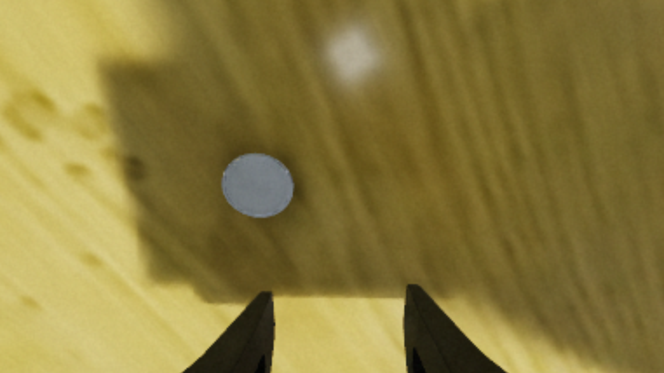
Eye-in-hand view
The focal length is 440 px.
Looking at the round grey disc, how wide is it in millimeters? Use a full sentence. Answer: For the round grey disc, the width is 20 millimeters.
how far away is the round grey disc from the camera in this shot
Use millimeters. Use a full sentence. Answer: The estimated depth of the round grey disc from the camera is 120 millimeters.
